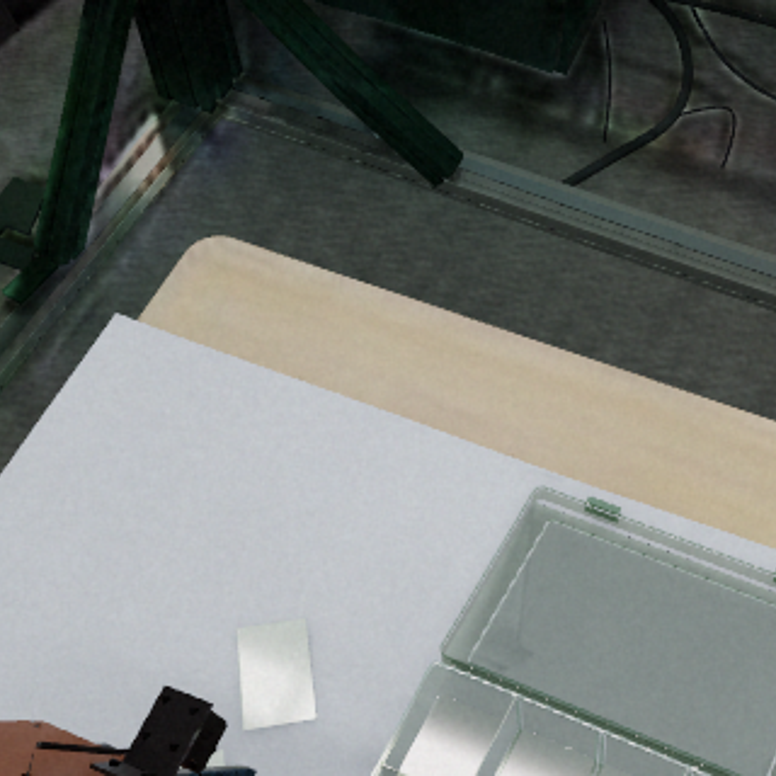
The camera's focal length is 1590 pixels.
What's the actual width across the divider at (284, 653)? 39 millimetres
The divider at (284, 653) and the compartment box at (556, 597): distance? 156 millimetres
